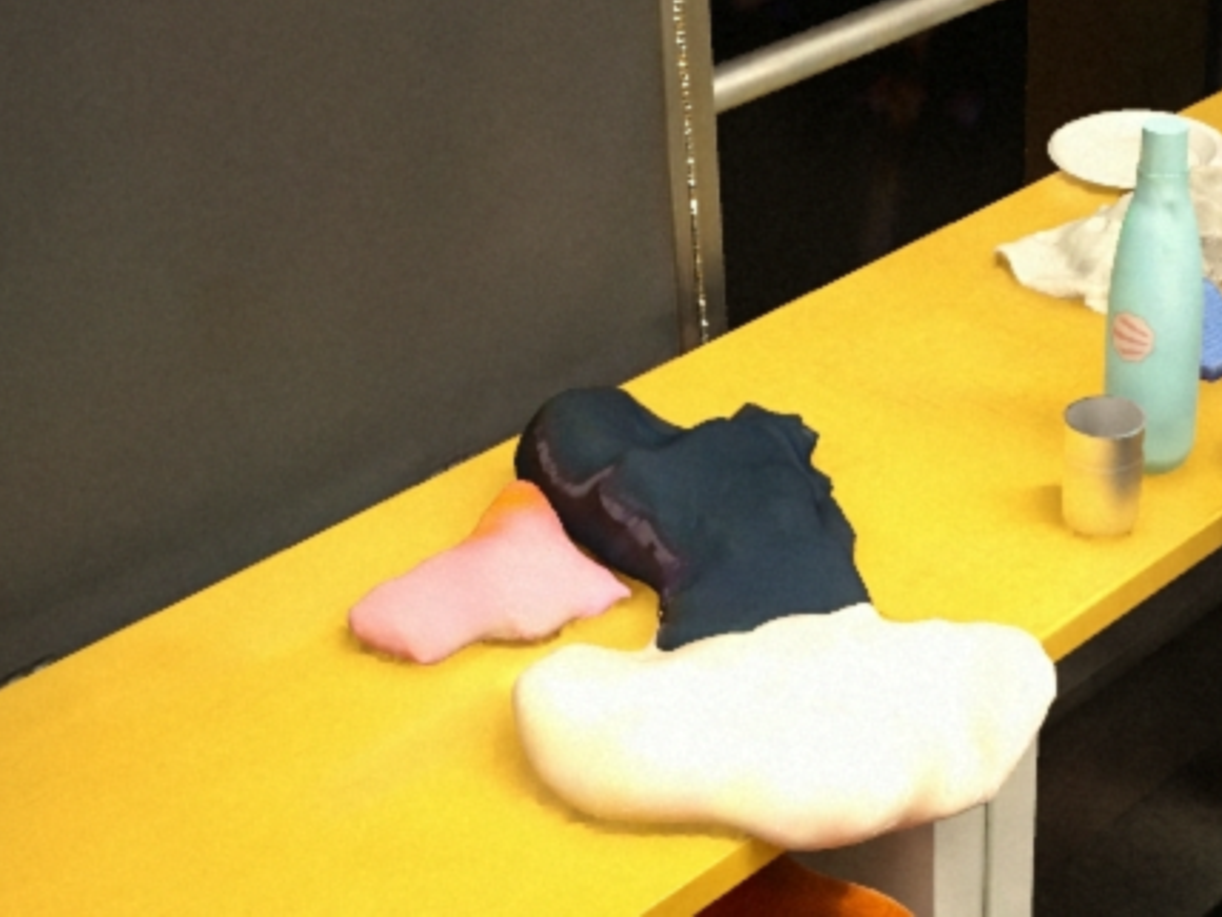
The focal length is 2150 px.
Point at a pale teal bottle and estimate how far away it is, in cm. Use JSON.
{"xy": [1160, 238], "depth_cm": 146.6}
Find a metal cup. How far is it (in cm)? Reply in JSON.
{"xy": [1106, 487], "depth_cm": 146.8}
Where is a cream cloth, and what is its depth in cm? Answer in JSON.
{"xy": [840, 735], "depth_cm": 126.2}
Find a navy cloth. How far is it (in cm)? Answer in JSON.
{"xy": [732, 504], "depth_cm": 142.6}
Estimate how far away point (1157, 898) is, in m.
2.239
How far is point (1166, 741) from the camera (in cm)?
245.5
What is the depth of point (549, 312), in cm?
169.0
